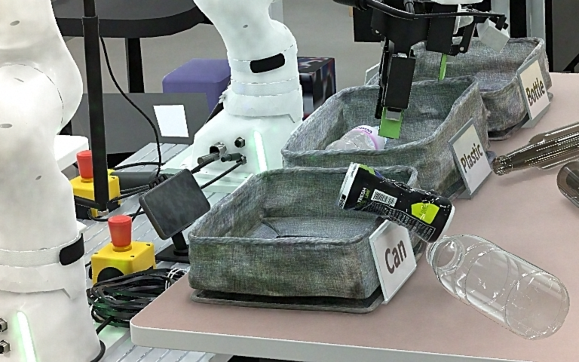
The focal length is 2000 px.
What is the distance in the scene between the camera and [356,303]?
2.314 metres

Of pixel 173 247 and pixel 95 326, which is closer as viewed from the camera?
pixel 95 326

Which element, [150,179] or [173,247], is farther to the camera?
[150,179]

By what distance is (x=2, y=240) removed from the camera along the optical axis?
8.262ft

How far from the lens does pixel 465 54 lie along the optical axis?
3.212 metres

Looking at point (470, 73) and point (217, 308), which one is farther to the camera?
point (470, 73)

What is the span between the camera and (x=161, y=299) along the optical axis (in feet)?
7.844

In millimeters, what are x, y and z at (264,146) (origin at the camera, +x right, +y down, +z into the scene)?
(-40, -56, 3255)

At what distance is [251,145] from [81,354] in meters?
0.783

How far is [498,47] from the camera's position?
7.369ft

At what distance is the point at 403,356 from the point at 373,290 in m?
0.144

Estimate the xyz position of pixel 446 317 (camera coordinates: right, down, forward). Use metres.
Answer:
(0.179, 0.155, 2.279)

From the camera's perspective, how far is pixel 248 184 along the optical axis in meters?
2.538

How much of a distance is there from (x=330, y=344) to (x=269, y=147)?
41.91 inches

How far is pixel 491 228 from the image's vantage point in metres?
2.569

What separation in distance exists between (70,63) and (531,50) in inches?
35.91

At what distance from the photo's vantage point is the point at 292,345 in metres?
2.240
